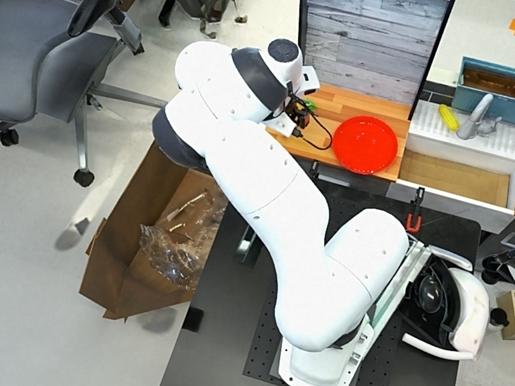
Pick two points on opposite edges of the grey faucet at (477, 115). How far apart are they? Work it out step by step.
Real size: about 12.7 cm
Edge pixels: (459, 138), (492, 98)
Size in the image = sqrt((492 - 459)^2 + (138 - 98)^2) = 52 px
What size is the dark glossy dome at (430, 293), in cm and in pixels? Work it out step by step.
Real size: about 7.7 cm
Edge pixels: (430, 275), (430, 312)
Size in the image = 312 - 275 = 37 px
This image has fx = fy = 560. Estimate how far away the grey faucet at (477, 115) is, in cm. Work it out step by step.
Distance = focal length * real size / size in the image = 560 * 12.7 / 52 = 136.8 cm
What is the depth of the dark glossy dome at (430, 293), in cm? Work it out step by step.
Distance = focal length * real size / size in the image = 560 * 7.7 / 37 = 116.5 cm
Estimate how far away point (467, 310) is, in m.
1.16
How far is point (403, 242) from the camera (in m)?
0.87
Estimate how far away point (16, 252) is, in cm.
205.2
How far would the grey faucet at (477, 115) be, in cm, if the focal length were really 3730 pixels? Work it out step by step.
Distance = focal length * real size / size in the image = 3730 * 12.7 / 52 = 911.0 cm
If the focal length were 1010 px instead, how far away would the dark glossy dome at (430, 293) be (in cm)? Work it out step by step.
Distance = focal length * real size / size in the image = 1010 * 7.7 / 37 = 210.2 cm
